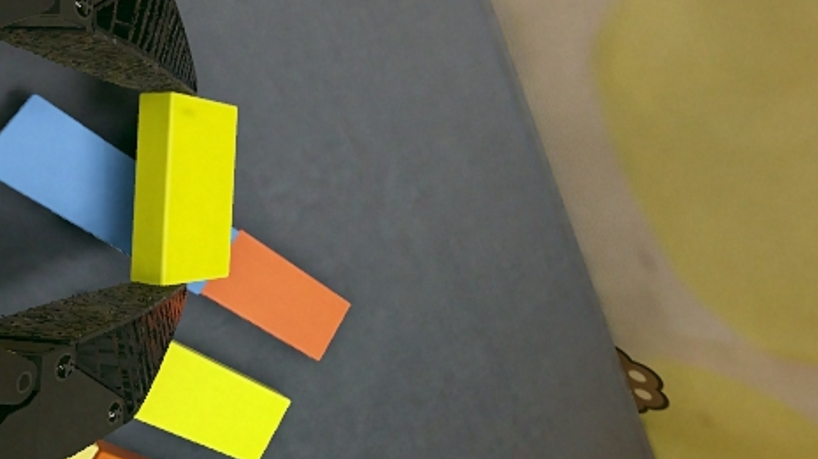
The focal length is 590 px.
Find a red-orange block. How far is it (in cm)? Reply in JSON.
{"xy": [284, 285], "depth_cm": 24.4}
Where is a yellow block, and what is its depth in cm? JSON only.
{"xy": [189, 174], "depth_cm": 18.0}
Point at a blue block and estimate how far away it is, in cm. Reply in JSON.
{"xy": [55, 173], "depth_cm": 19.2}
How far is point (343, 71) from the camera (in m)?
0.273
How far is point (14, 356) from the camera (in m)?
0.106
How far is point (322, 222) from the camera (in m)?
0.270
